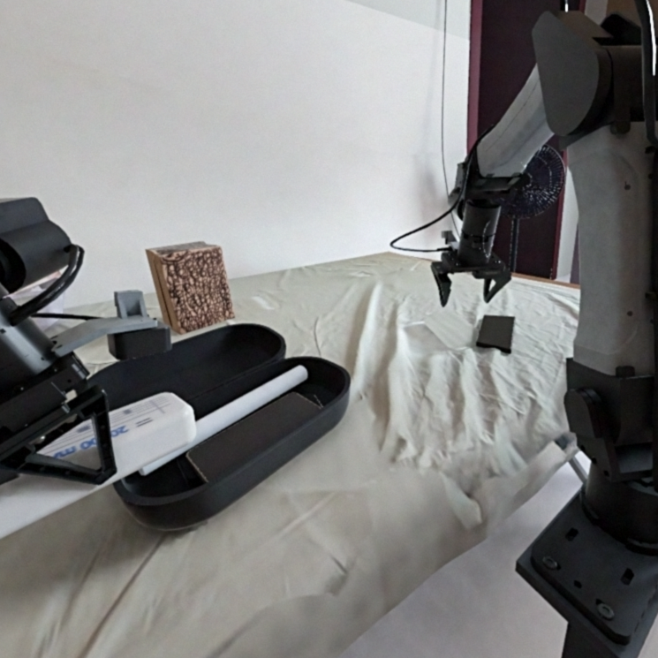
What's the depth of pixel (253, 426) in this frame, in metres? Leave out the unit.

0.473

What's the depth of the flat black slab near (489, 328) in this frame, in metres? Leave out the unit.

0.691

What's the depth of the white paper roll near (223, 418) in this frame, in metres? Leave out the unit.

0.480

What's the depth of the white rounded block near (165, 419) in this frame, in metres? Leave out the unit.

0.344

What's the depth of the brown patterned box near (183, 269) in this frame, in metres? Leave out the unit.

0.835

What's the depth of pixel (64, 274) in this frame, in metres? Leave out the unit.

0.288

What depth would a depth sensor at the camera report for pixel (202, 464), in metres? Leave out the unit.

0.425

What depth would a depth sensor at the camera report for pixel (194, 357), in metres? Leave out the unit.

0.665

